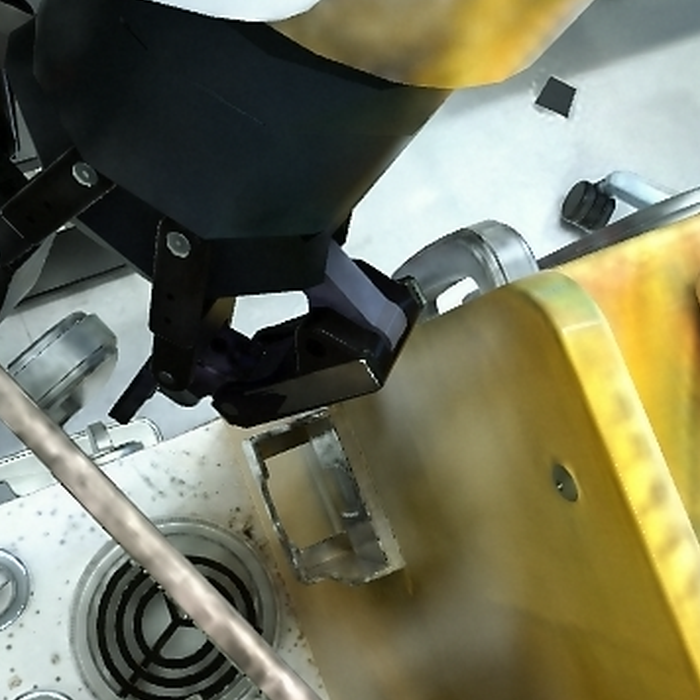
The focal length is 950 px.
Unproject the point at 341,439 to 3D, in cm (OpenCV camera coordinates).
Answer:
(-0.4, 3.5, 37.2)

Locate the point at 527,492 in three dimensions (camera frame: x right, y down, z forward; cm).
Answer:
(4.6, 3.7, 25.2)

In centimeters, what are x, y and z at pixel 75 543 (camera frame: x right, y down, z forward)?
(-17.8, 12.6, 60.7)

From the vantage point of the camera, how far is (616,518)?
215 mm

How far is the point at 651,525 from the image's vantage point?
0.683 feet

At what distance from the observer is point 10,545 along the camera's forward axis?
59.6 centimetres

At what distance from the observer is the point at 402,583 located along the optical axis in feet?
1.270

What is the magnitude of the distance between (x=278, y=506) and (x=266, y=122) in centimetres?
44.2

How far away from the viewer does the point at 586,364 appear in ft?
0.686

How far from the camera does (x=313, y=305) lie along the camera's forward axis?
0.725ft

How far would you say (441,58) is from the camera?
0.427ft

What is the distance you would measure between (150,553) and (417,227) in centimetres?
113.0

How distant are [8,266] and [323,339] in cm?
9.6

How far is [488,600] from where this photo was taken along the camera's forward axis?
0.305m

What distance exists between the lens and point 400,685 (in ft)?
1.474
